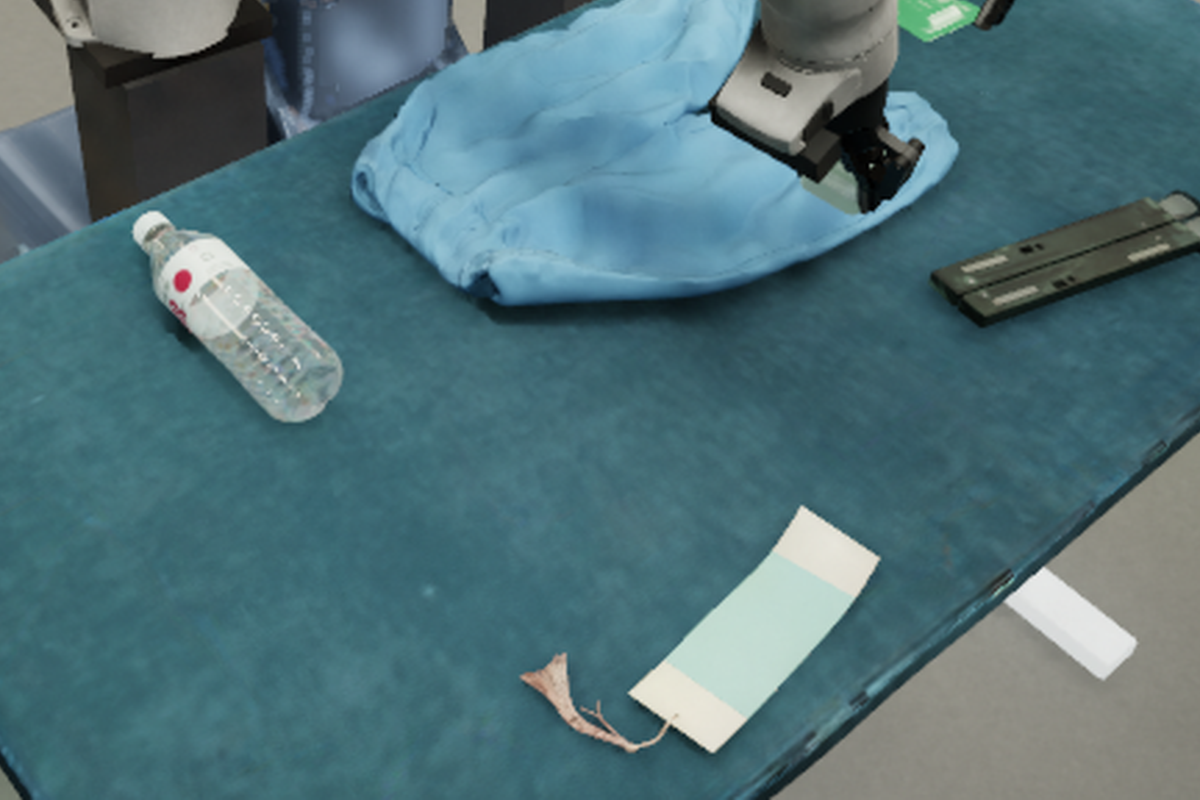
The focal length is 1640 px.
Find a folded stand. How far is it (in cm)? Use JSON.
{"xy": [1037, 281], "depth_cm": 135.4}
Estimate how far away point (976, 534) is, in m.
1.177
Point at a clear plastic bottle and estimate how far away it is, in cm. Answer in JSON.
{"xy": [284, 381], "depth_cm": 116.2}
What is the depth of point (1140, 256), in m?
1.385
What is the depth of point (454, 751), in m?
1.022
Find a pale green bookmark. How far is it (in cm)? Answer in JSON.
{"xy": [754, 612], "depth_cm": 111.3}
